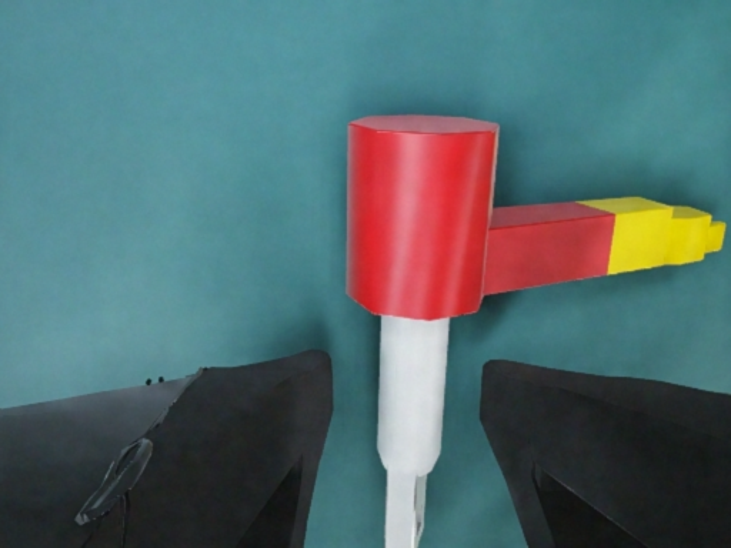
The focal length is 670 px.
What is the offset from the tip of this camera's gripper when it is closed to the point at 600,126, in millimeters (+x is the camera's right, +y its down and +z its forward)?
(32, -38, 4)

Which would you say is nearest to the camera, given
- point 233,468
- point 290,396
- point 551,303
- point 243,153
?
point 233,468

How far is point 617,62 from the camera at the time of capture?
10.7cm

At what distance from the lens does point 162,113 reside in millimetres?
90

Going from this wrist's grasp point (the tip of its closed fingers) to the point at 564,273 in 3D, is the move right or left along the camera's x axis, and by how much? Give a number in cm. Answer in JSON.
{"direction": "right", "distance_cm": 2.4}

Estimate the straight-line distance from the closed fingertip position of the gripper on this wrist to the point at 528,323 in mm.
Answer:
26

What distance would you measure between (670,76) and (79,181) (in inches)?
3.67

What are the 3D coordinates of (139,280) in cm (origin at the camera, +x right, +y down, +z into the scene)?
(-3.3, 0.1, 9.7)

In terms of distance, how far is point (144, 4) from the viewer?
0.086 metres

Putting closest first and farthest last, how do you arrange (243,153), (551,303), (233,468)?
(233,468)
(243,153)
(551,303)

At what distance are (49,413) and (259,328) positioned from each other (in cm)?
5.6

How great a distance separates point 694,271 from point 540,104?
47 millimetres

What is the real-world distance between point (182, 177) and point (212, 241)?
0.010m

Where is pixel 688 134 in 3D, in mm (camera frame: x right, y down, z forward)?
(56, -24, 116)

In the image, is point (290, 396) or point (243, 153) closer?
point (290, 396)

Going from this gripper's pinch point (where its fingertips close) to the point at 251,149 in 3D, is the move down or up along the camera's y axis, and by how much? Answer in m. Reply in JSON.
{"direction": "up", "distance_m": 0.032}

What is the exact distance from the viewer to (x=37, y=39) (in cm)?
8.3

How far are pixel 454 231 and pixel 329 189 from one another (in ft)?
0.076

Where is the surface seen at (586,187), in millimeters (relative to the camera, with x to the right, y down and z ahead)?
(37, -15, 113)

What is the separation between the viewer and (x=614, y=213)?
103 mm

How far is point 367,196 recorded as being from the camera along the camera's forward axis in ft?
0.286

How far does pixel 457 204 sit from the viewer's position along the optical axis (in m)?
0.085

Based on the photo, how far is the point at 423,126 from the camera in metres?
0.087

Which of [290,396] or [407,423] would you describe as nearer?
[290,396]

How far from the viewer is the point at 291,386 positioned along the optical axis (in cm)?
7.2

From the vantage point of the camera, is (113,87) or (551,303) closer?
(113,87)

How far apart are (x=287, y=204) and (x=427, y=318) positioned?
28 millimetres
